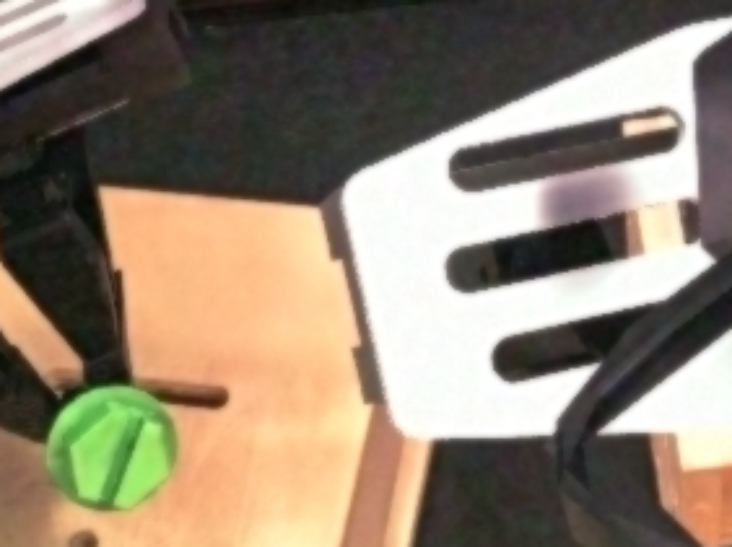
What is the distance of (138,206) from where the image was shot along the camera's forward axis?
0.576 meters

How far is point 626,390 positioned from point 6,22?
0.260 m

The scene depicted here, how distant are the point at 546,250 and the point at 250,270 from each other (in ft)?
0.953

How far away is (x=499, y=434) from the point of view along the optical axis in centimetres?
26.1

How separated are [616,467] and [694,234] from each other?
0.699 ft

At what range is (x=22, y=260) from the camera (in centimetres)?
41.9

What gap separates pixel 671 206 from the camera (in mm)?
527

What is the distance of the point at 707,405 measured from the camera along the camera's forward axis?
26.7cm

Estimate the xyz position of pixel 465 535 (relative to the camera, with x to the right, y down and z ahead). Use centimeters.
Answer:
(3.6, 9.5, 61.7)

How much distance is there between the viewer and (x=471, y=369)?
26.1 cm

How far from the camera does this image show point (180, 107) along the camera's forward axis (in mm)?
739

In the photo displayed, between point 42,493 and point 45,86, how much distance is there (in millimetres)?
158

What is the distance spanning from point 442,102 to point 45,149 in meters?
0.320

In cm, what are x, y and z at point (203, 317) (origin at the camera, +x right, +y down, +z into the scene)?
(-5.1, 1.4, 54.9)

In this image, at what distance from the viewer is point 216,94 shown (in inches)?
29.14

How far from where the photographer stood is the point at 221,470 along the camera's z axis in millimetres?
520

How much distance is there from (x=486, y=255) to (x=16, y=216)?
163mm

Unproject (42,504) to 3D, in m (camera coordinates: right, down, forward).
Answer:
(-0.097, 0.069, 0.522)
